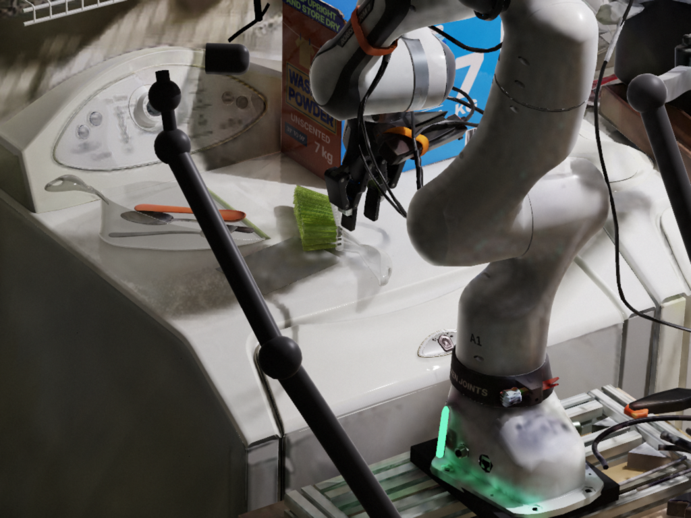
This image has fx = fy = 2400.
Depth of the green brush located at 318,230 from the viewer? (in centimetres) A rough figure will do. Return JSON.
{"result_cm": 329}
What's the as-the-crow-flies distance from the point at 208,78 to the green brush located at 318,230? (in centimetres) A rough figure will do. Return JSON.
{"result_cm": 37}
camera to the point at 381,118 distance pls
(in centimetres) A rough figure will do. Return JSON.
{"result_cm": 313}
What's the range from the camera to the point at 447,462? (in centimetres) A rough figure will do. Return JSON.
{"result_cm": 295}
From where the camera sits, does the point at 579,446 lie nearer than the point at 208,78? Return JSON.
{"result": true}
